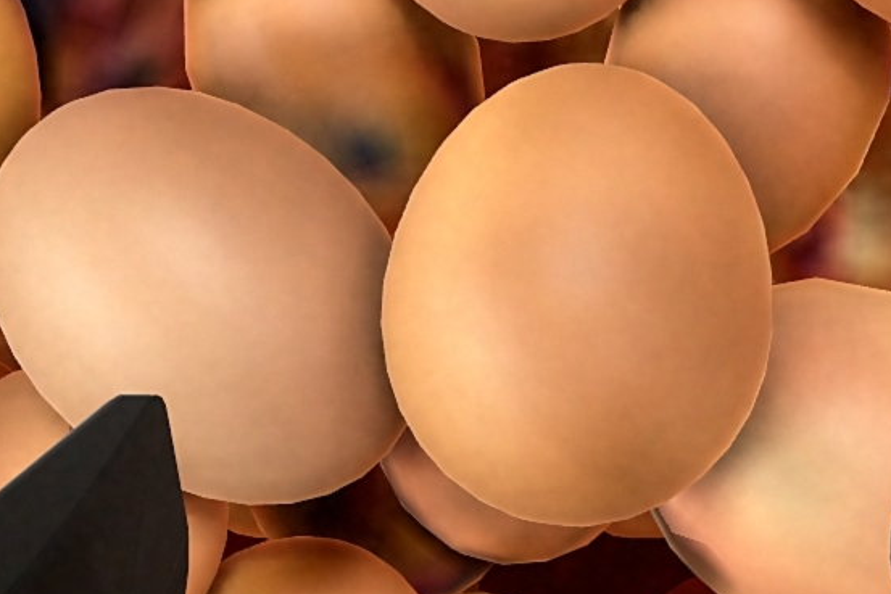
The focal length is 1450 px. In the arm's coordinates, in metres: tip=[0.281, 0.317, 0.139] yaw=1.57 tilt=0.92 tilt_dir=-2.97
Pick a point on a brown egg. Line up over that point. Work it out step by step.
Brown egg: pixel (625, 329)
Where the gripper would land: (680, 551)
Offset right in the picture ≈ 0.000 m
Offset up in the picture ≈ 0.016 m
Picture right, in the arm's axes = (cos(yaw), sin(yaw)) = (cos(1.57), sin(1.57)) = (0.001, 1.000)
Picture up, in the arm's axes = (-sin(yaw), cos(yaw)) = (-1.000, 0.001)
Move = offset right × picture right + offset up × picture up = 0.000 × (0.001, 1.000) + 0.016 × (-1.000, 0.001) = (-0.016, 0.000) m
Goal = tip + move = (0.281, 0.317) + (-0.016, 0.000) = (0.265, 0.317) m
Distance to move = √((-0.016)² + 0.000²) = 0.016 m
Lined up already (within 0.02 m)? 0.016 < 0.02, so yes
